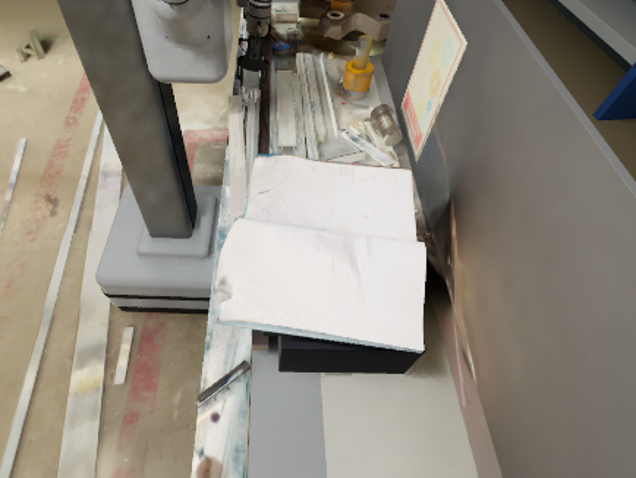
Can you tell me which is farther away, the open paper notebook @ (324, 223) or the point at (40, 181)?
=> point at (40, 181)
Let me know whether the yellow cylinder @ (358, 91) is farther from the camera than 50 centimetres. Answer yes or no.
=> yes
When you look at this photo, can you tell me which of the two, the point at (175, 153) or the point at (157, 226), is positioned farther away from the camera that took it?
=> point at (157, 226)
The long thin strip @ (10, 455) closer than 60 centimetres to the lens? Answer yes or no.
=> no
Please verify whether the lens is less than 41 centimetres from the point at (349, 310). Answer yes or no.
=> no
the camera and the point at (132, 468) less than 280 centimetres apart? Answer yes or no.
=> yes
